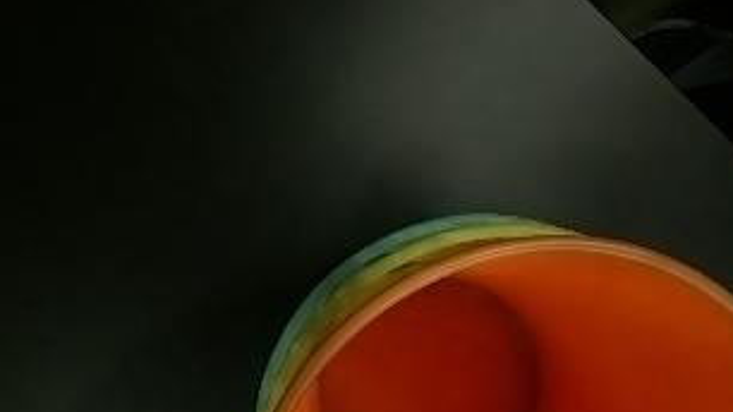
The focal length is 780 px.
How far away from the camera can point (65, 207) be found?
208 mm

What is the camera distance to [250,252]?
8.42 inches

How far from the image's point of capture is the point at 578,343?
0.508 ft

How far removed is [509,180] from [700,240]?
62mm

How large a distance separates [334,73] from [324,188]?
0.102ft

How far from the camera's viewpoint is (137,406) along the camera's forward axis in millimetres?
212

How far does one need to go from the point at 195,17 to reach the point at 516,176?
0.318ft

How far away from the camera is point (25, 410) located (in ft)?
0.68

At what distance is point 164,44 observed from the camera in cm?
21.0

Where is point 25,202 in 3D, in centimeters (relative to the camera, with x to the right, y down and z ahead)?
(-8.9, -0.1, 20.7)

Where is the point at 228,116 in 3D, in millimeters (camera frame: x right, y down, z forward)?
(-37, -24, 212)

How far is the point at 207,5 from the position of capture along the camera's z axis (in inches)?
8.30

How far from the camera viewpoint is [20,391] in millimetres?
208

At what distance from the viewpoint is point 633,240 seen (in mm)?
227

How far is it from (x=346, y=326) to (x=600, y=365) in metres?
0.08

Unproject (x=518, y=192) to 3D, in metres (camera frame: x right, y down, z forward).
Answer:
(0.043, -0.003, 0.223)
